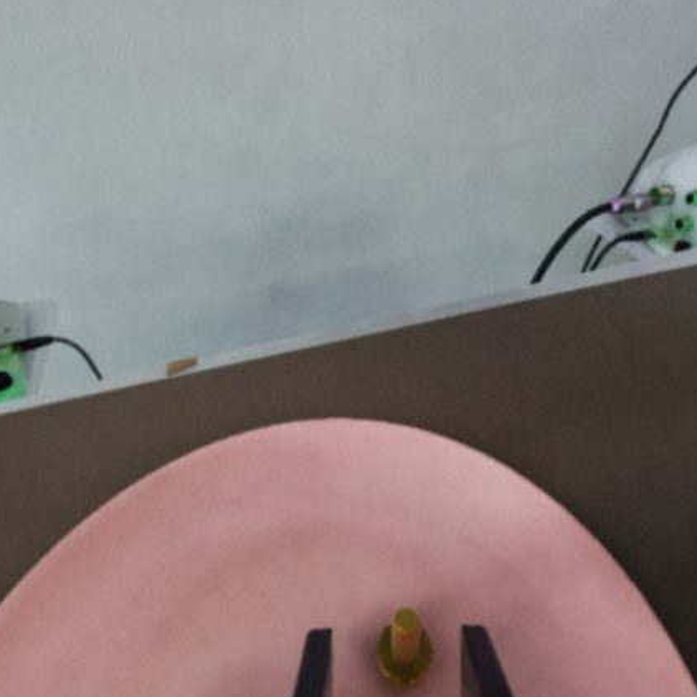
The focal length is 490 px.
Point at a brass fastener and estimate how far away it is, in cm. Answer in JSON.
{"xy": [410, 658], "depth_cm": 14.1}
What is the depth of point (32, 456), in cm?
22.3
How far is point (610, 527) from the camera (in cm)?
19.2
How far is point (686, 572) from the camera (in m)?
0.178
